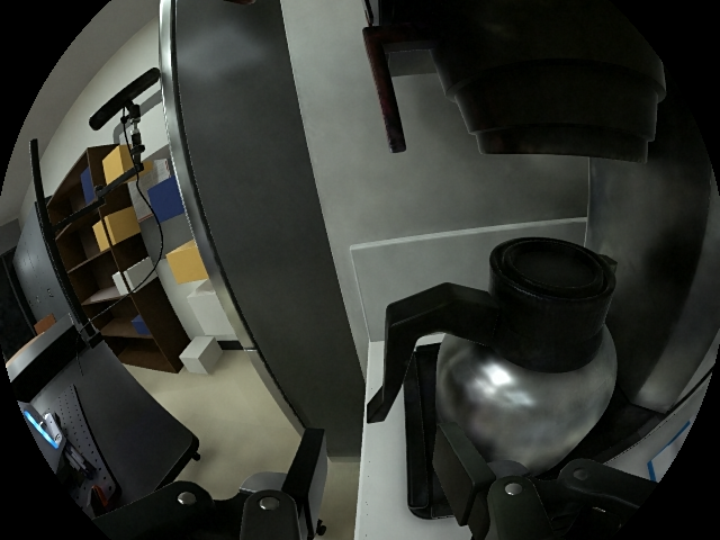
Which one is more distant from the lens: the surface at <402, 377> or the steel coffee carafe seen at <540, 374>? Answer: the surface at <402, 377>
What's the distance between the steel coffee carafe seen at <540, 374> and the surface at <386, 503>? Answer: 174 mm
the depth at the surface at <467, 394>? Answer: 140 mm
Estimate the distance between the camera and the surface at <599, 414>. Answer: 93 mm
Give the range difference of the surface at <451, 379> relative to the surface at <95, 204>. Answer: -274 mm
